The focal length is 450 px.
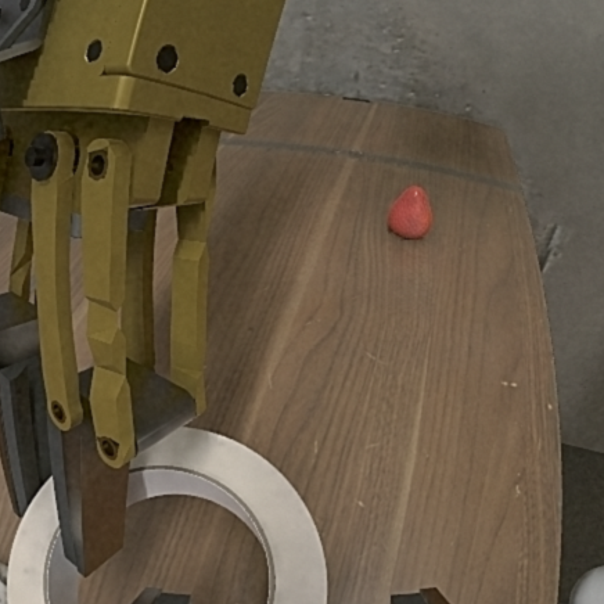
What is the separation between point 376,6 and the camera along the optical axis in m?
0.593

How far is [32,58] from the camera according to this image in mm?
71

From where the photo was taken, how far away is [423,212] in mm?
403

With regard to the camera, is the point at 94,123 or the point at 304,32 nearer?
the point at 94,123

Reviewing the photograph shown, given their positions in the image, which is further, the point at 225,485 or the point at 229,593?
the point at 229,593

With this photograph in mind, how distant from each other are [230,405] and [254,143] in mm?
401

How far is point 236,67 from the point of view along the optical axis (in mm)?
84

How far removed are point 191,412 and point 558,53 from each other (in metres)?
0.745

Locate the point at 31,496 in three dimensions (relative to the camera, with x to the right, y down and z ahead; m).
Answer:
(-0.100, 0.067, 0.131)

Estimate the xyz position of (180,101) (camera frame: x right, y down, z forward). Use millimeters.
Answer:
(-22, -38, 75)

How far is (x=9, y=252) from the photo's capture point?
0.425 m

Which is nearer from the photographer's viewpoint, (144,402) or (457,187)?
(144,402)

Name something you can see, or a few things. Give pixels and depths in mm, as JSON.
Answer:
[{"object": "cream tape roll", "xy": [164, 470], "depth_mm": 143}, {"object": "red strawberry", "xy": [412, 218], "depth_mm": 404}]

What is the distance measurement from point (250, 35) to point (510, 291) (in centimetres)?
35.7

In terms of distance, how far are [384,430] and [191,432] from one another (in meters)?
0.160

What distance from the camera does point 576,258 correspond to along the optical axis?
776 millimetres

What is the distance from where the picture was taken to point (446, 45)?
0.605 meters

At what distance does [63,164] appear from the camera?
7.9 cm
